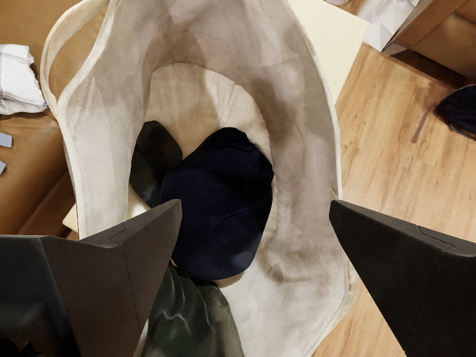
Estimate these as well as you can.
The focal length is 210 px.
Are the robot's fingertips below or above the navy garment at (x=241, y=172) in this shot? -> Below
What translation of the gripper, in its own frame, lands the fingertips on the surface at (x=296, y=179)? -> Right by 10.3 centimeters / down by 7.9 centimeters / forward by 26.6 centimeters
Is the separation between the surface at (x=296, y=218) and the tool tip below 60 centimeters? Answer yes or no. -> Yes
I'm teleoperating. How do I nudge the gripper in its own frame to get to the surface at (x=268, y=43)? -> Right by 2.8 centimeters / up by 11.5 centimeters / forward by 19.1 centimeters
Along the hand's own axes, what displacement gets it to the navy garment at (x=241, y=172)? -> Right by 0.9 centimeters / down by 8.3 centimeters / forward by 31.2 centimeters
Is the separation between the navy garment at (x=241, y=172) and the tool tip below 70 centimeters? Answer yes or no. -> Yes
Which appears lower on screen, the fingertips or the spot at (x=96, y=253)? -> The spot at (x=96, y=253)
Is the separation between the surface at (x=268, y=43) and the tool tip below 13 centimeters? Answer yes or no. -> No
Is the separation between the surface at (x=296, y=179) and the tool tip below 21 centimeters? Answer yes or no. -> No
